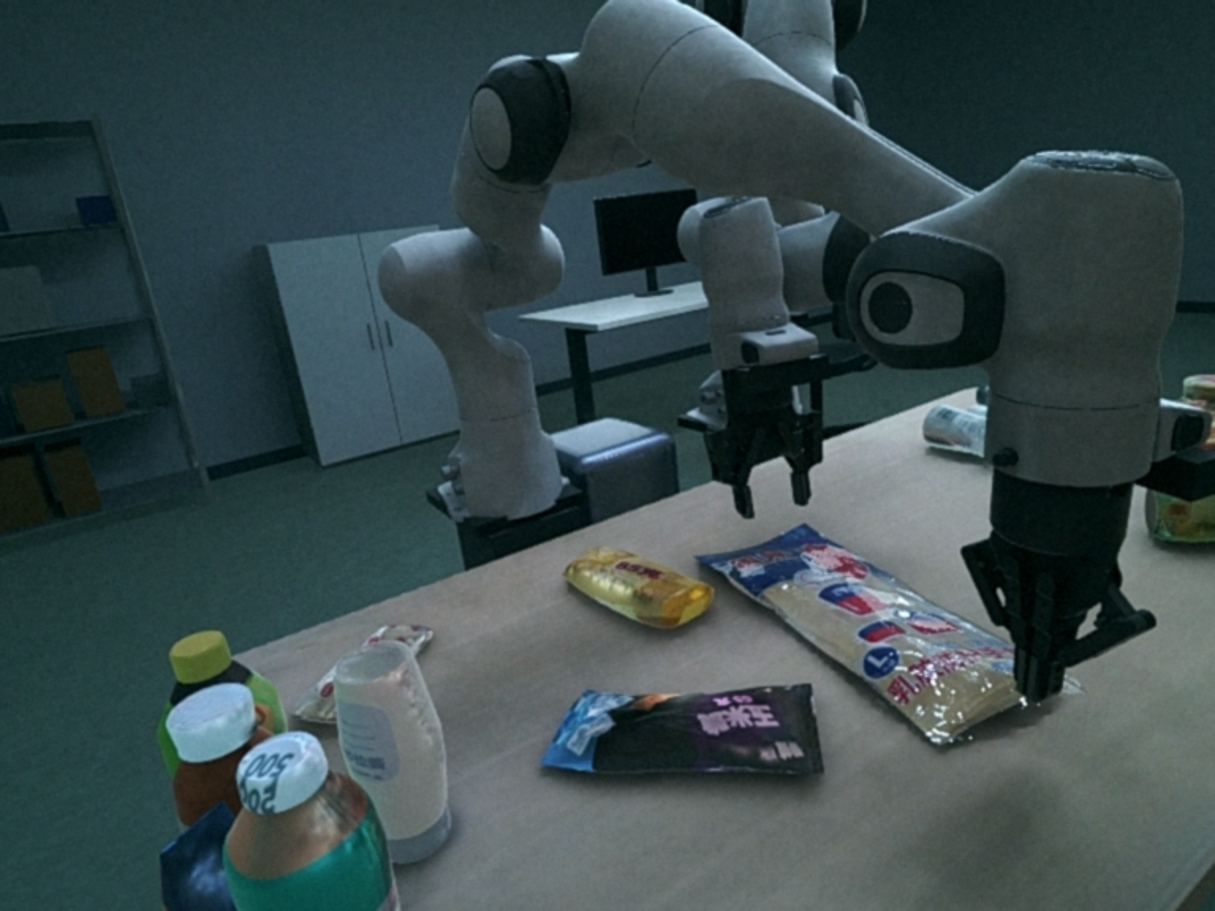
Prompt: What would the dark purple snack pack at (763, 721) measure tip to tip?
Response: 20.1 cm.

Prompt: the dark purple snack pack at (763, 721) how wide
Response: 5.5 cm.

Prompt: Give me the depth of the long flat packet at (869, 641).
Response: 62.3 cm.

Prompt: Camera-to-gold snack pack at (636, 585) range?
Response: 75.4 cm.

